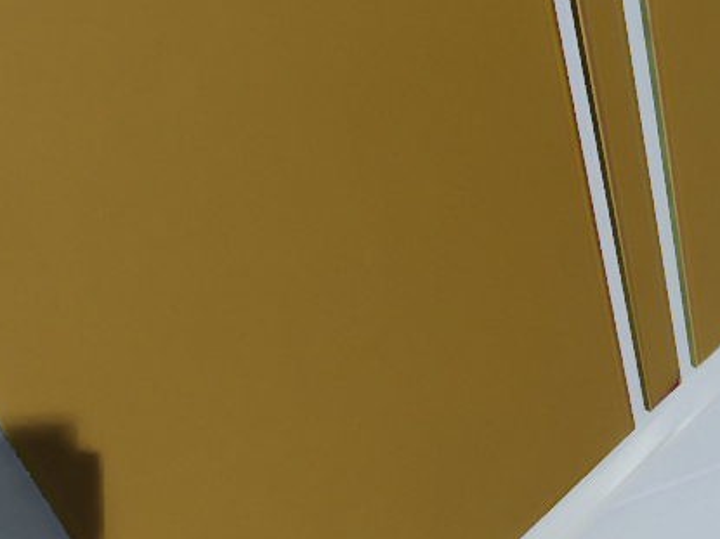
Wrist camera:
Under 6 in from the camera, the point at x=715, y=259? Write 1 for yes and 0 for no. 0
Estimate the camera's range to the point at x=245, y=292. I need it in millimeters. Around 171 mm.
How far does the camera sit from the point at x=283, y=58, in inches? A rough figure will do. Around 6 in.
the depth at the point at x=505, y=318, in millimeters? Around 216 mm.
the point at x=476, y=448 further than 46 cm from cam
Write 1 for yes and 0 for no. 0
